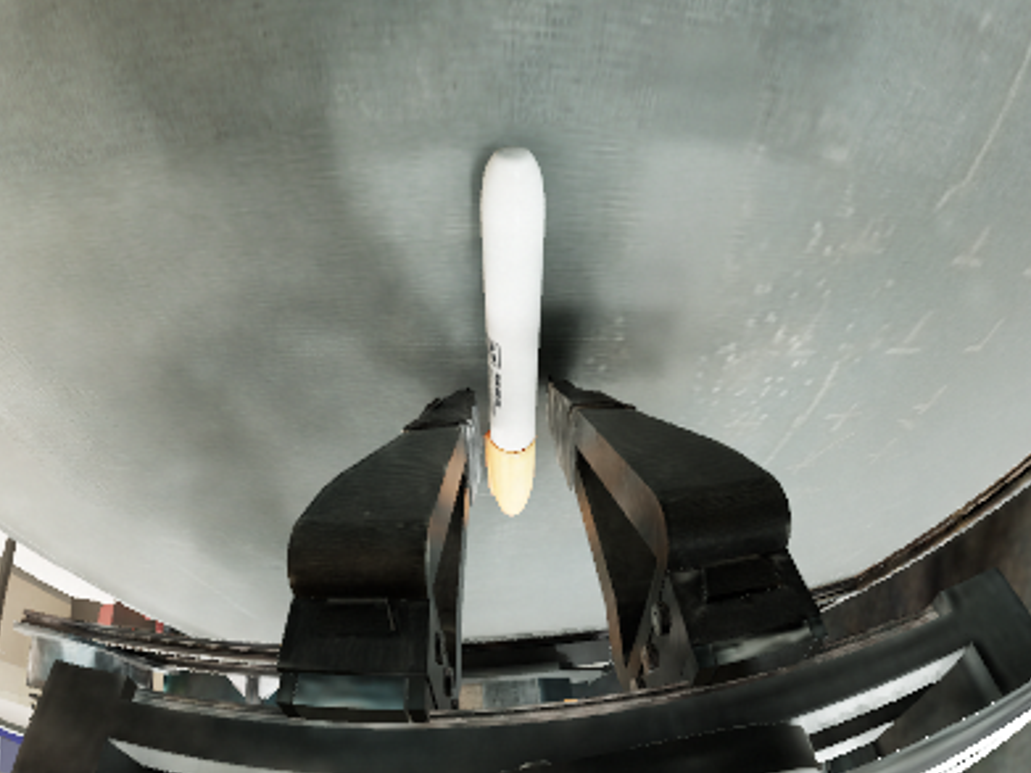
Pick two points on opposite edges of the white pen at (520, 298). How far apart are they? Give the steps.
Actual size ≈ 1.1 cm
Edge pixels: (485, 298), (540, 298)
Size in the image = 540 - 485 = 55 px
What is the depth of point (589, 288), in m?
0.120
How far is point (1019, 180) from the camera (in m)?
0.094
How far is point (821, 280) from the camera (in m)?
0.123
